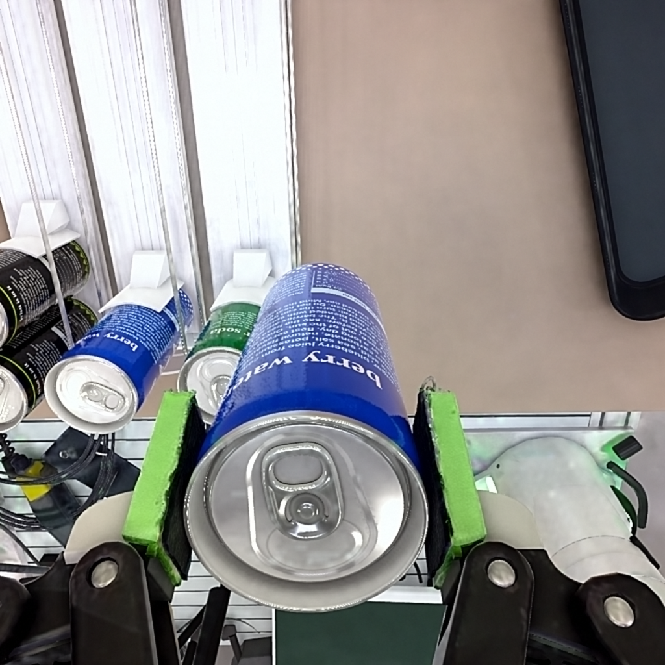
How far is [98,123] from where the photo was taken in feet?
1.147

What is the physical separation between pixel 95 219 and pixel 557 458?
0.548 meters

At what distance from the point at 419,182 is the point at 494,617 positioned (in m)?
0.334

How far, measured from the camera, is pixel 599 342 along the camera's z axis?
0.428m

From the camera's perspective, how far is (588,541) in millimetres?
498

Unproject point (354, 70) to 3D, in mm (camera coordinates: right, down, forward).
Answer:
(15, -179, 345)

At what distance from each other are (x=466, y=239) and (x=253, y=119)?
18.1 centimetres

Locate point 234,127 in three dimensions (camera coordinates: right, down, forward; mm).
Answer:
(-68, -143, 351)

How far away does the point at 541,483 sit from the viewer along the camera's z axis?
57.5 centimetres

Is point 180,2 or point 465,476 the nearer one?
point 465,476

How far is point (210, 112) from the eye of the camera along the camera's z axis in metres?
0.347

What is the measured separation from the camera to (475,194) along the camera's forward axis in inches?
14.89

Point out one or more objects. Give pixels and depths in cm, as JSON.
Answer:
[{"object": "blue water can", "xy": [271, 506], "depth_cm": 10.7}]

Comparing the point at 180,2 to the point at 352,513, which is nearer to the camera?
the point at 352,513

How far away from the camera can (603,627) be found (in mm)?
82

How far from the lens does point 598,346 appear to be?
430mm

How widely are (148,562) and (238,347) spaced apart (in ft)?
0.624

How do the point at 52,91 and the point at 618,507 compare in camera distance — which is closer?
the point at 52,91
